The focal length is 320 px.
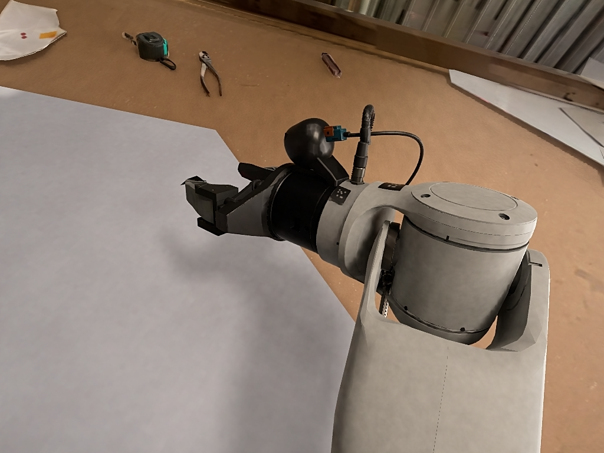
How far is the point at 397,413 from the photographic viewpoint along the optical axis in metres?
0.165

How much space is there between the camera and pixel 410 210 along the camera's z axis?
0.208 meters

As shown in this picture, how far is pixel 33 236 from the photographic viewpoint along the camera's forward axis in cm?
44.2

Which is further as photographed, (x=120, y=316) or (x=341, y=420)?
(x=120, y=316)

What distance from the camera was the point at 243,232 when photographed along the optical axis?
276mm

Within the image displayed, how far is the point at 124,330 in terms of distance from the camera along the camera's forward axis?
392 millimetres

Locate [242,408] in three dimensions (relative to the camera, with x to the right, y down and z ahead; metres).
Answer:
(-0.068, 0.206, 0.367)

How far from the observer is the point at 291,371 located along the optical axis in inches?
15.79

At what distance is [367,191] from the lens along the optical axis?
239mm

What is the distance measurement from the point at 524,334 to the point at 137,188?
1.748 ft

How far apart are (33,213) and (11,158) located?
5.09 inches

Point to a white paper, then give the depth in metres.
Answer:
(42, 25), 0.777 metres

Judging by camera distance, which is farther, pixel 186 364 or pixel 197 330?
pixel 197 330

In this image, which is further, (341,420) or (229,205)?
(229,205)

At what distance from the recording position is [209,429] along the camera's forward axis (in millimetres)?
349

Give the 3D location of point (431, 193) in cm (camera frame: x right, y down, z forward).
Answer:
(8.4, -2.2, 20.9)

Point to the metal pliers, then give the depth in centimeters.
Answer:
[205,56], 81.7 centimeters

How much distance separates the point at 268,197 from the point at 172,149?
391 millimetres

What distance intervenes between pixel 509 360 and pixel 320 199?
6.25 inches
